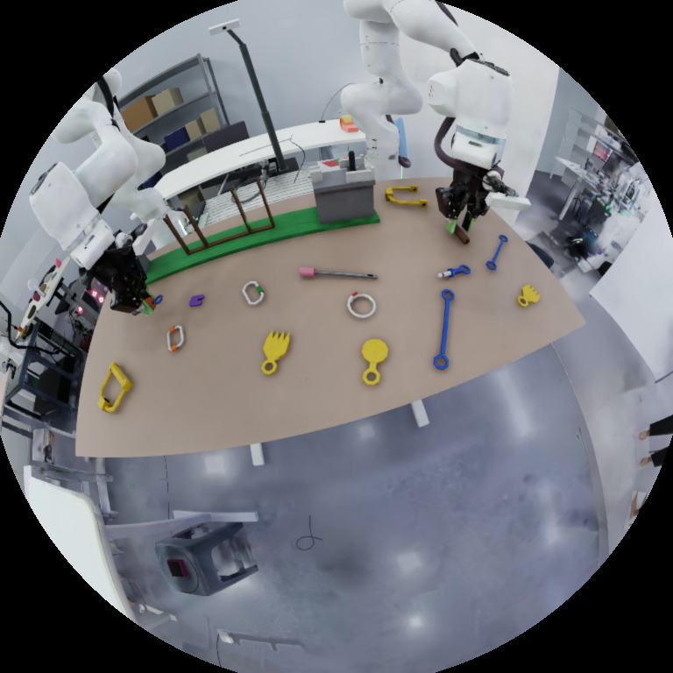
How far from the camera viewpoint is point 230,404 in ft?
1.06

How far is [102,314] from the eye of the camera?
47.9 cm

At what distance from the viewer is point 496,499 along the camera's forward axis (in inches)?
32.13

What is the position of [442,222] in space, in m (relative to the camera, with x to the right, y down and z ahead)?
(0.244, -0.262, 0.473)

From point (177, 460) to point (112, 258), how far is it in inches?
51.34

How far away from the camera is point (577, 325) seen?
312mm

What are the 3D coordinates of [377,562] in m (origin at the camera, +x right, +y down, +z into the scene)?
(0.188, 1.041, 0.757)

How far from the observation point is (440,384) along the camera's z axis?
30.5cm

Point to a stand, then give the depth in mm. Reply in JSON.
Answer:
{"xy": [350, 207], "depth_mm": 456}

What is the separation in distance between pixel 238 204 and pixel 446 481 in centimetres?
129.8

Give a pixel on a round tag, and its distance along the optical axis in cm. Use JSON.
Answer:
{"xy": [373, 350], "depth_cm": 33.4}

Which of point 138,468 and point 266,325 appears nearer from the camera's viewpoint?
point 266,325

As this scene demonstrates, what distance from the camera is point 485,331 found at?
334mm

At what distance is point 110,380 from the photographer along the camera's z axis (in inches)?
14.34

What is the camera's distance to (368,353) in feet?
1.09

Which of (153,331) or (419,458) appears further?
(419,458)

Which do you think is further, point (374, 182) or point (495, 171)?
point (374, 182)

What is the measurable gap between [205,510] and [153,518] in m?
0.46

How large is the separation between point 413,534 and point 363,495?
322 millimetres
